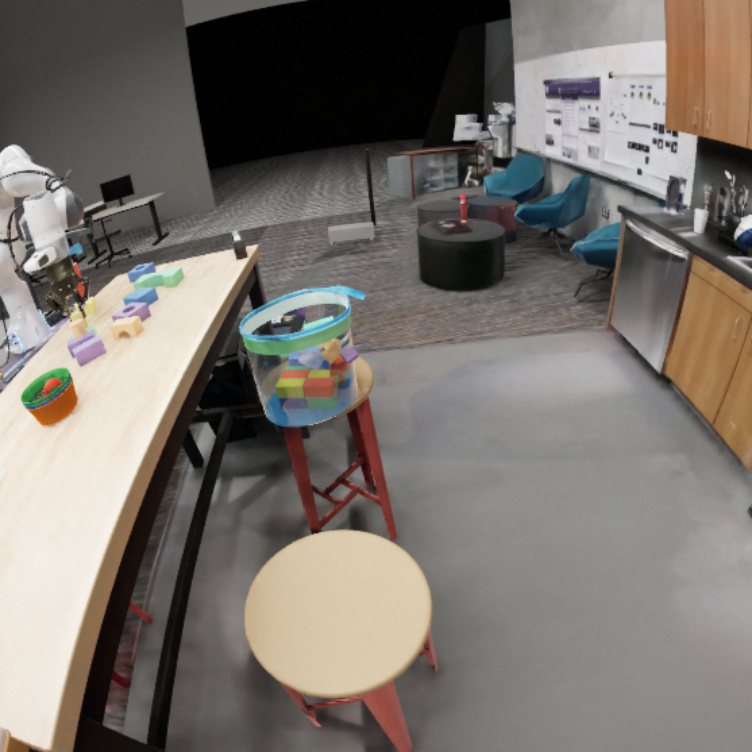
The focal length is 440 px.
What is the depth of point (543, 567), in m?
1.42
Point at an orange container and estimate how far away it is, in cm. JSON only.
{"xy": [62, 411], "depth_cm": 68.2}
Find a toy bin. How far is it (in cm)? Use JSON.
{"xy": [307, 326], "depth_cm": 118.5}
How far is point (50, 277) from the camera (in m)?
0.84
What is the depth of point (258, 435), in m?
2.14
